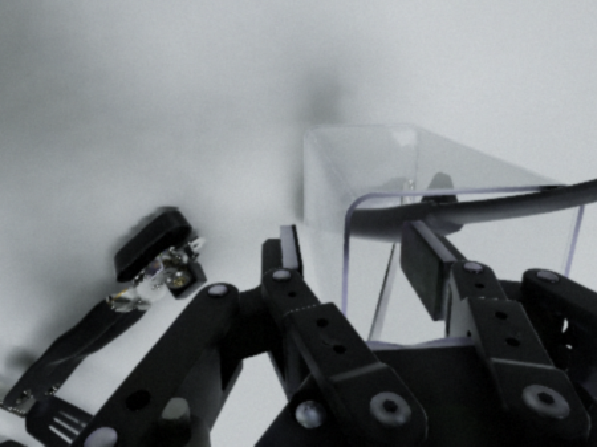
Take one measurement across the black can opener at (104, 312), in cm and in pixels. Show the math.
Actual size ≈ 20.2 cm
Edge pixels: (5, 395), (197, 236)
Size in the image = √((197 - 5)² + (395 - 236)²) = 249 px
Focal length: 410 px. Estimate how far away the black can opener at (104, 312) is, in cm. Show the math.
Distance = focal length × actual size / size in the image = 410 × 20.2 / 249 = 33.3 cm
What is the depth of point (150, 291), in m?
0.33
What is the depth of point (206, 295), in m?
0.11
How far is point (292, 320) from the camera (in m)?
0.09
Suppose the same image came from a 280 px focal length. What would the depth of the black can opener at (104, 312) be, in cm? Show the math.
Distance = focal length × actual size / size in the image = 280 × 20.2 / 249 = 22.7 cm
